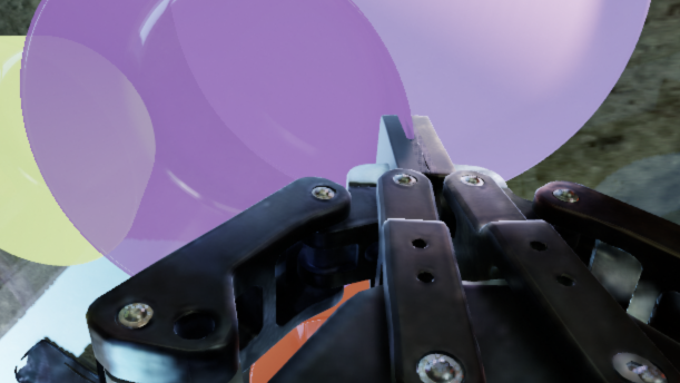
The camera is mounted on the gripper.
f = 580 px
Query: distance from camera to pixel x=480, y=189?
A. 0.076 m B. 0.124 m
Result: B. 0.124 m
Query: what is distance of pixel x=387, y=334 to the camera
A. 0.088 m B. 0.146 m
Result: A. 0.088 m
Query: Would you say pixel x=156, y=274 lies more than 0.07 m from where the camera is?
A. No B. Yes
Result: B. Yes
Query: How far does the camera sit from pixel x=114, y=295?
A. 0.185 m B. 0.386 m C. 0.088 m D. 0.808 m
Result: C. 0.088 m
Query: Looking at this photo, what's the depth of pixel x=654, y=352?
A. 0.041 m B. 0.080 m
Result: B. 0.080 m
